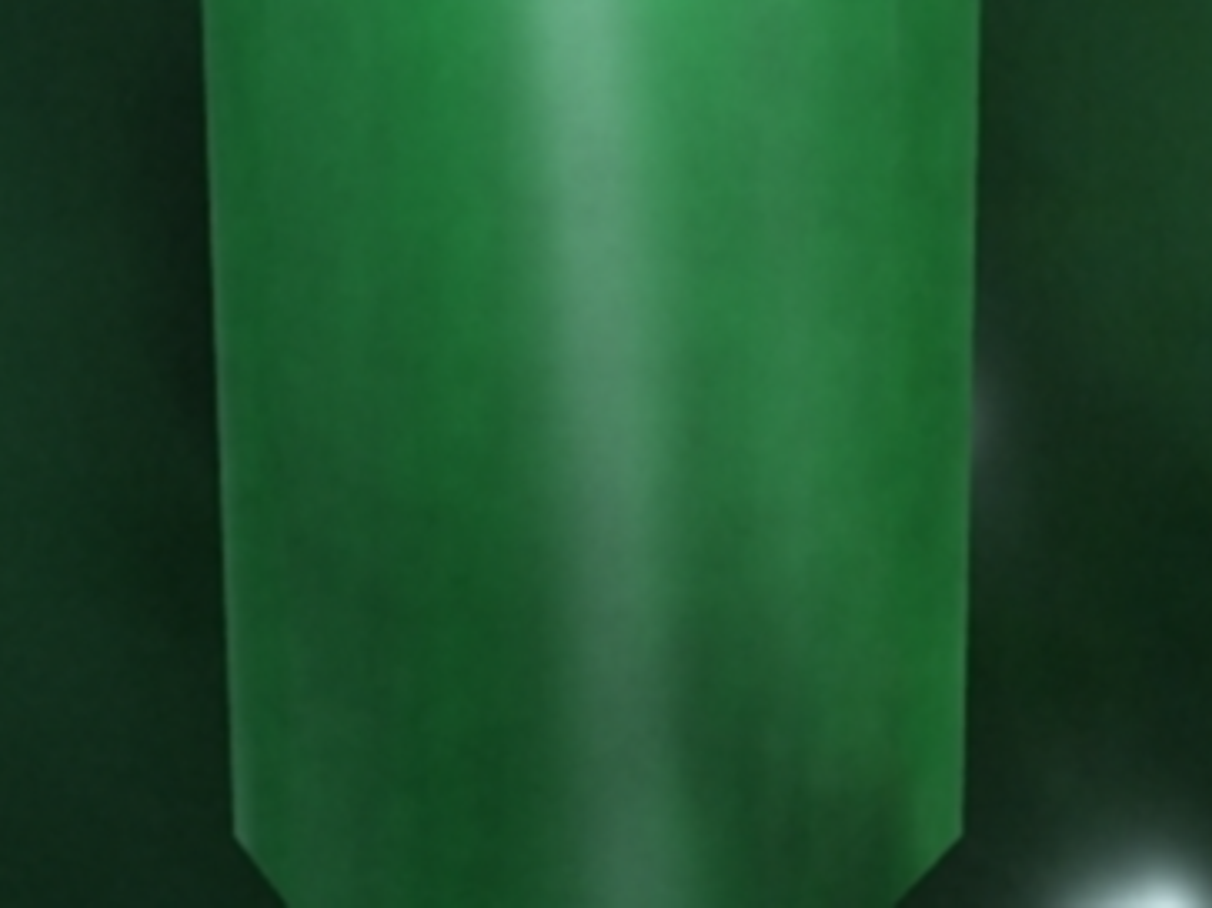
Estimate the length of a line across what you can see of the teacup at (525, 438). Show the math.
Actual size: about 4.4 cm
Edge pixels: (221, 438), (970, 438)
Apparent size = 970 - 221 = 749 px
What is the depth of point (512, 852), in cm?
10.5
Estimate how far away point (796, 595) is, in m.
0.11
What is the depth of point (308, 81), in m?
0.10
